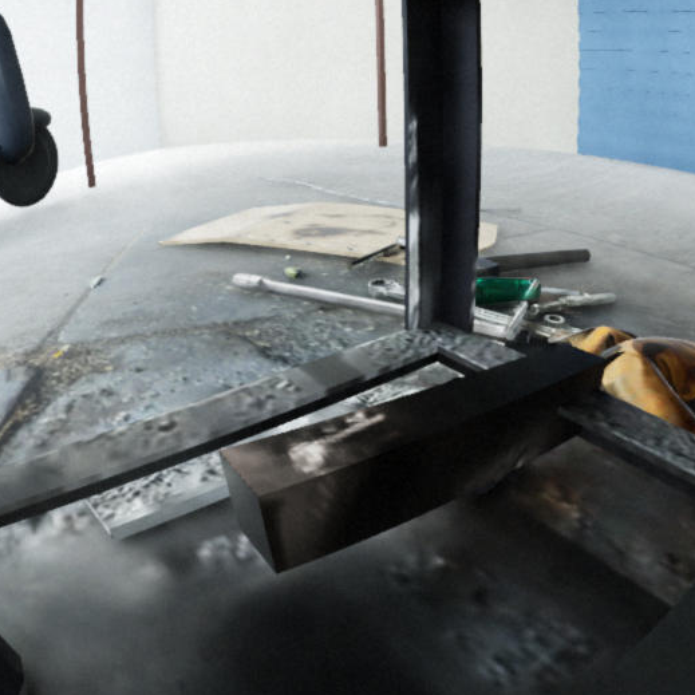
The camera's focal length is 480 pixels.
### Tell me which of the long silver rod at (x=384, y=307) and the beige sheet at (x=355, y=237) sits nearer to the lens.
The long silver rod sits closer.

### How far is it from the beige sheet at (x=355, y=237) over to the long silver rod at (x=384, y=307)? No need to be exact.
It's about 26cm.

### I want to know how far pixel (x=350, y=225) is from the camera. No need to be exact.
Pixel (x=350, y=225) sits about 72cm away.

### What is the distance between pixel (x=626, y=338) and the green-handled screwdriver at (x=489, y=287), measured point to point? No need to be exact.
Close to 14cm.

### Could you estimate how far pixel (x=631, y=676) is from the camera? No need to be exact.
Close to 6cm.

